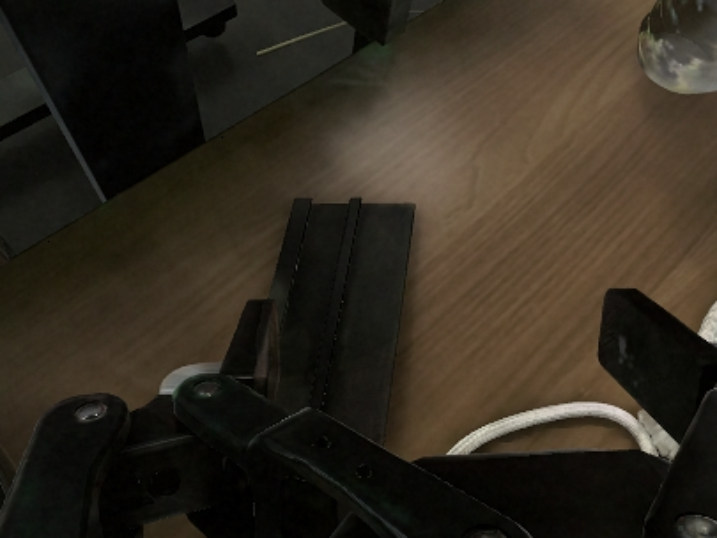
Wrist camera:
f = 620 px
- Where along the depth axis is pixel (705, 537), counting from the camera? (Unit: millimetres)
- Roughly 76 mm from the viewpoint.
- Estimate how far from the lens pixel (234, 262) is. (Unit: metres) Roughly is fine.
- Around 0.31 m.
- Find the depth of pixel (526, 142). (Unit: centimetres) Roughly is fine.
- The depth is 35 cm.
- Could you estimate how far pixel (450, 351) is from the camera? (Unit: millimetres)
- Around 302 mm.
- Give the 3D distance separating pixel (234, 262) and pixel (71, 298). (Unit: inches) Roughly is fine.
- Close to 3 in.
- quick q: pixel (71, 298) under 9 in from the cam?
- no
